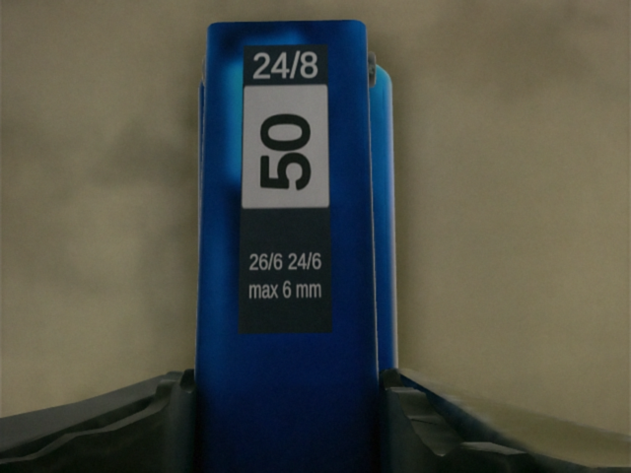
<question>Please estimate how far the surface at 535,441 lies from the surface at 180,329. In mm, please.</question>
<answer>Roughly 101 millimeters.</answer>
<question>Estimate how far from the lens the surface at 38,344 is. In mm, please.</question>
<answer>It's 140 millimeters away.</answer>
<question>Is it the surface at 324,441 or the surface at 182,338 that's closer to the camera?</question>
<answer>The surface at 324,441 is nearer the lens.</answer>
